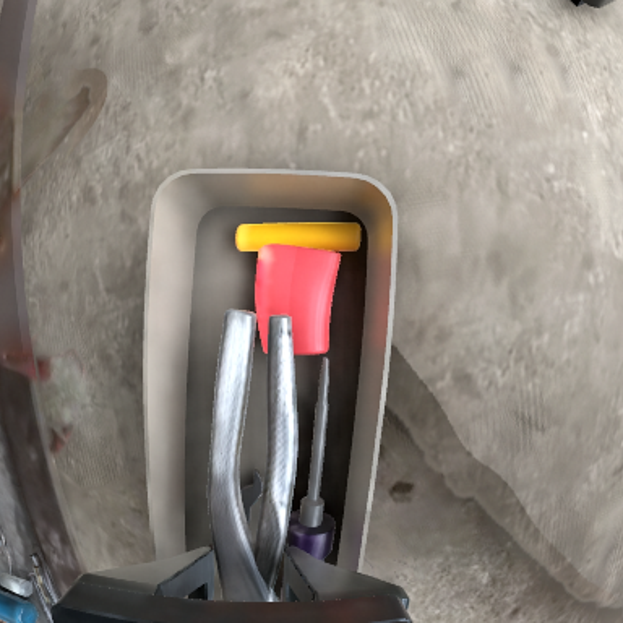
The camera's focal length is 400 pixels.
Which way and how far, horizontally and vertically, to line the fingers up with the blue handled screwdriver at (8, 604)? -> left: 19.2 centimetres; down: 12.6 centimetres
Report the horizontal and vertical correction that brings the gripper in line with the purple handled small screwdriver at (310, 519). -> right: 2.4 centimetres; up: 1.4 centimetres
Please estimate how far the purple handled small screwdriver at (310, 519) lies ahead of the gripper tips along its pointing axis. -> 0.8 centimetres
Estimate the camera's range to the blue handled screwdriver at (8, 604). -> 21.2 centimetres
